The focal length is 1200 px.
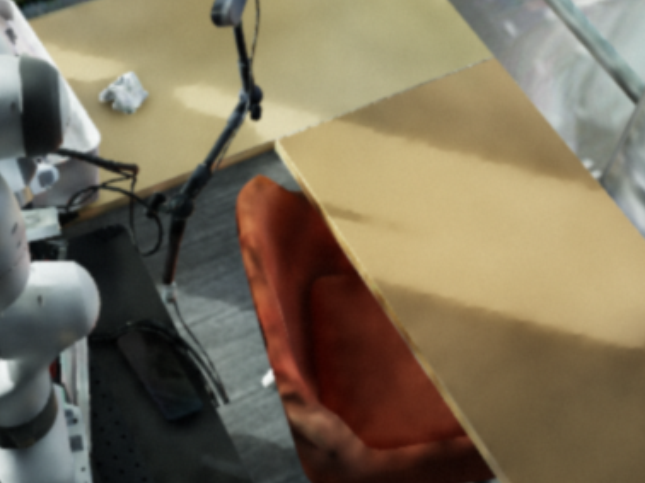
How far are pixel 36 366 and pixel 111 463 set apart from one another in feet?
1.161

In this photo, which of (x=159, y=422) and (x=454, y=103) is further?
(x=454, y=103)

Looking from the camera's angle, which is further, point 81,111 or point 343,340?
point 343,340

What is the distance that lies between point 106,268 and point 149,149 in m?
0.273

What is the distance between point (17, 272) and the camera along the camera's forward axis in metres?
1.310

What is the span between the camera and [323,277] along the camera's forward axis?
7.913 ft

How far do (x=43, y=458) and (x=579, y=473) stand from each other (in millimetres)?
830

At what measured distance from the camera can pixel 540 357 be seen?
2.004 metres

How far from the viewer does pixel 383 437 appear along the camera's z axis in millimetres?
2228

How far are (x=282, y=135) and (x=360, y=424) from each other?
0.555 m

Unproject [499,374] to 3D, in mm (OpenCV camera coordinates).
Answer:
(292, 220, 1977)

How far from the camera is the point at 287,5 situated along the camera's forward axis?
2401 mm

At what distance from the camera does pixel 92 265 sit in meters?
1.994

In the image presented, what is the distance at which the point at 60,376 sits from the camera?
6.111ft

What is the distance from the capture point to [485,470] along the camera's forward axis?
2.174m

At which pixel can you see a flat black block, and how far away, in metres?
[166, 388], 1.870 metres

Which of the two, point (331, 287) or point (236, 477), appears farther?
point (331, 287)

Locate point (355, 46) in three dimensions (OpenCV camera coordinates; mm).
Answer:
(65, -380, 2358)
